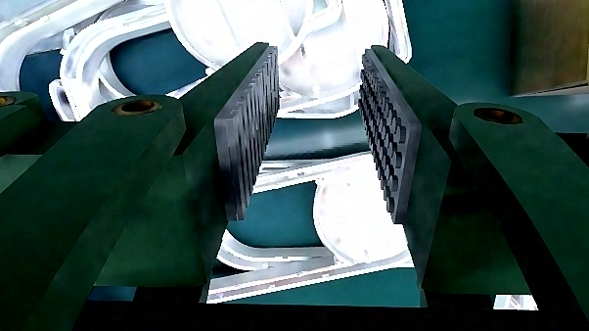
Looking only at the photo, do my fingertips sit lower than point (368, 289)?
no
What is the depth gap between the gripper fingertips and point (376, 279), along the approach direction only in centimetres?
3.3 centimetres
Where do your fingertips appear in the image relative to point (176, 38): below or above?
below
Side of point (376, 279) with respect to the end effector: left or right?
right
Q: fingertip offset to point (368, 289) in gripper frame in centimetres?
right by 3.1 centimetres, down by 14.2 centimetres and forward by 3.1 centimetres
